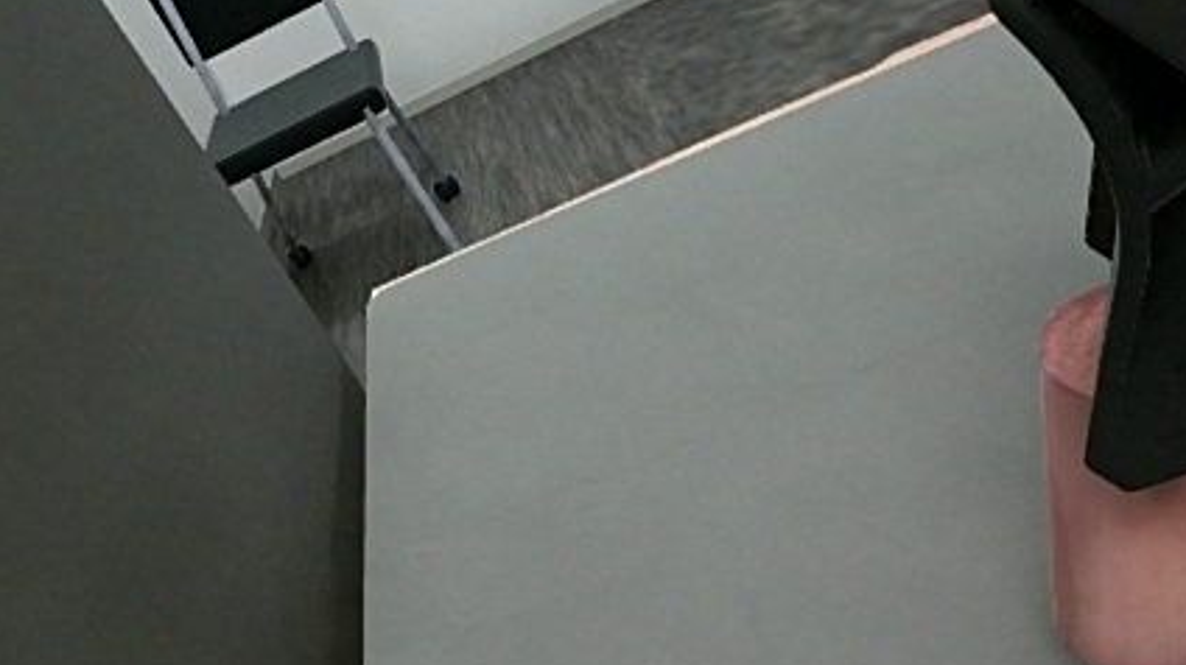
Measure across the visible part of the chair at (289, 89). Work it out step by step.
True size: about 45.4 cm
Opposite edges: (209, 131), (377, 45)
Apparent size = sqrt((377 - 209)^2 + (131 - 45)^2) = 189 px
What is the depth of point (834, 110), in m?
0.537
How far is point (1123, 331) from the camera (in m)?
0.161
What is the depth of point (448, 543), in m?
0.408
